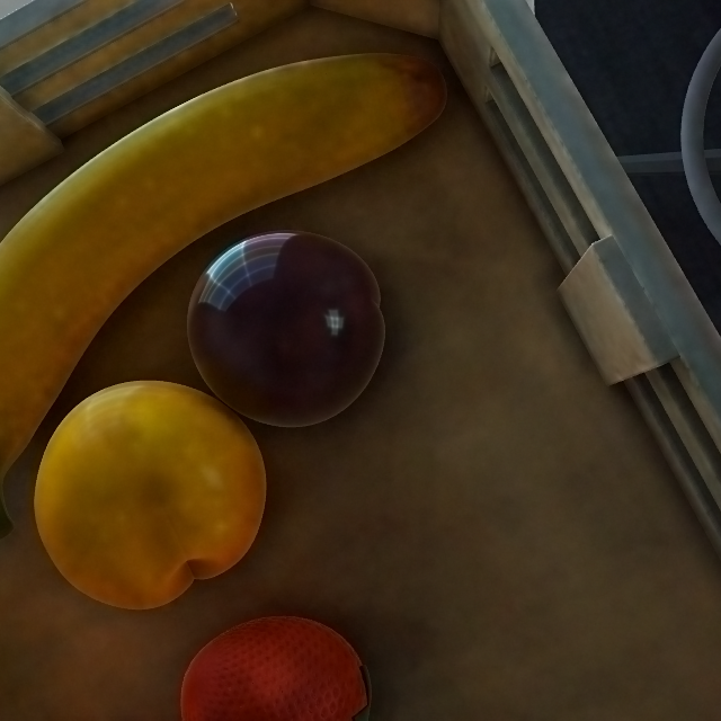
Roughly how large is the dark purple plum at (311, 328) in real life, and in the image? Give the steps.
Physical size ≈ 5.2 cm
Endpoints: (187, 328), (385, 328)
Size in pixels = 385 - 187 = 198 px
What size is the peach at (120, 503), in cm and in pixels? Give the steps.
Physical size ≈ 5.9 cm
Endpoints: (44, 546), (250, 432)
Size in pixels = √((250 - 44)² + (546 - 432)²) = 235 px
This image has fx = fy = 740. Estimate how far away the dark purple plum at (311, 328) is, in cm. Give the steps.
Distance = focal length × physical size / size in pixels = 740 × 5.2 / 198 = 19.4 cm
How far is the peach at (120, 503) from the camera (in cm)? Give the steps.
Distance = focal length × physical size / size in pixels = 740 × 5.9 / 235 = 18.6 cm
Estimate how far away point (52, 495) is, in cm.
18.3
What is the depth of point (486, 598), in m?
0.207
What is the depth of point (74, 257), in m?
0.202
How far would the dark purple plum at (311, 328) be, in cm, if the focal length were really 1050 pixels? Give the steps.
Distance = focal length × physical size / size in pixels = 1050 × 5.2 / 198 = 27.6 cm
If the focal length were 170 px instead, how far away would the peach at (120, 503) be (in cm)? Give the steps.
Distance = focal length × physical size / size in pixels = 170 × 5.9 / 235 = 4.3 cm
